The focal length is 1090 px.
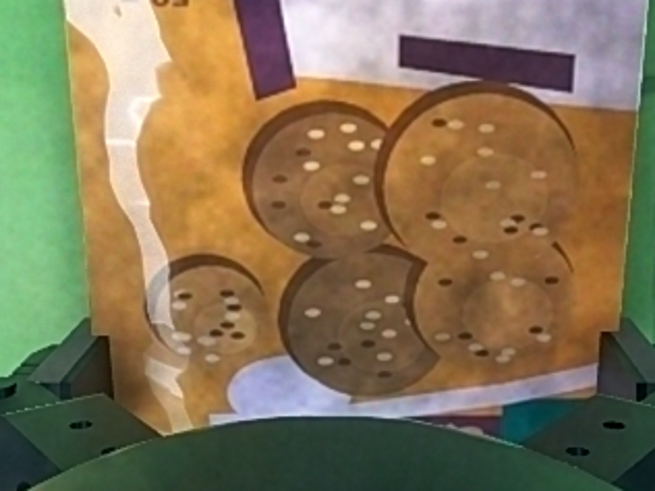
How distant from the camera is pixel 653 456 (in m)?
0.115

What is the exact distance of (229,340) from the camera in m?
0.178

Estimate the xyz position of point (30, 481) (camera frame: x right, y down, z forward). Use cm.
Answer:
(-3.1, 2.5, 12.1)

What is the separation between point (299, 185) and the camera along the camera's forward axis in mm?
166

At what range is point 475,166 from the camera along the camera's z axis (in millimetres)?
165

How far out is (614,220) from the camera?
0.169 meters

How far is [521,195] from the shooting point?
0.167 metres

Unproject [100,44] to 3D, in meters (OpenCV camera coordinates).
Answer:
(-0.033, -0.029, 0.158)

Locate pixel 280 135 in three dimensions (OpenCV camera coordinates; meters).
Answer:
(-0.007, -0.017, 0.163)

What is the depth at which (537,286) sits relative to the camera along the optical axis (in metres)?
0.174

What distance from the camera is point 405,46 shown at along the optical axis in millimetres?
157

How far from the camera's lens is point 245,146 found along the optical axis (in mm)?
164
